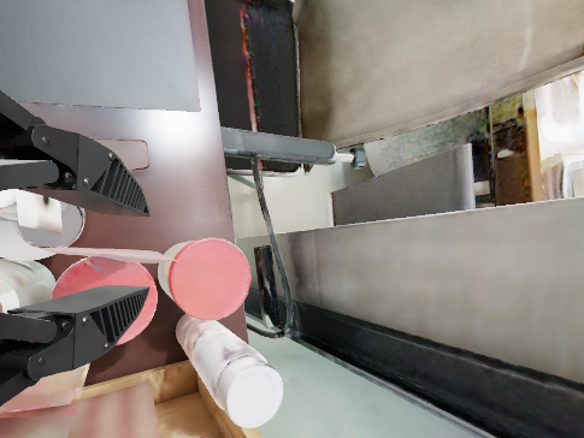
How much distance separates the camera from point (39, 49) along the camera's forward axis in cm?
28.2

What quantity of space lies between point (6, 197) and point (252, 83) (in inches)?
27.34

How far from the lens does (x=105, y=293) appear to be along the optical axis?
0.14 metres

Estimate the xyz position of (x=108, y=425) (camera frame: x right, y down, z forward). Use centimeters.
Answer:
(-15.6, 17.6, 21.1)

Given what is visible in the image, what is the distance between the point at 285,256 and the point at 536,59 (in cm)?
53.9

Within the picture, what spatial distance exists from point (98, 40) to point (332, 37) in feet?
1.95

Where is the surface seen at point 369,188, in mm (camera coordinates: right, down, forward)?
(291, -106, 1211)

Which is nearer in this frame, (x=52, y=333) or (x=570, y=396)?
(x=52, y=333)

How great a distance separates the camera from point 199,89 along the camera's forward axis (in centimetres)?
36.7

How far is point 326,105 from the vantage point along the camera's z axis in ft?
2.46

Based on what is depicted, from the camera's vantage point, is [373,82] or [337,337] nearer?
[337,337]

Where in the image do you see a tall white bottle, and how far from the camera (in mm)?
[205,342], 230 mm

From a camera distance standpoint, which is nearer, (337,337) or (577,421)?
(577,421)

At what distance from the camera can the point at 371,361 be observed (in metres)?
0.45

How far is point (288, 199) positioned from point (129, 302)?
46.50 inches

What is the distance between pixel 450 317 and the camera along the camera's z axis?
378mm

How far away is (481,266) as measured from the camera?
0.35 meters

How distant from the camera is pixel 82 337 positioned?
0.10 meters
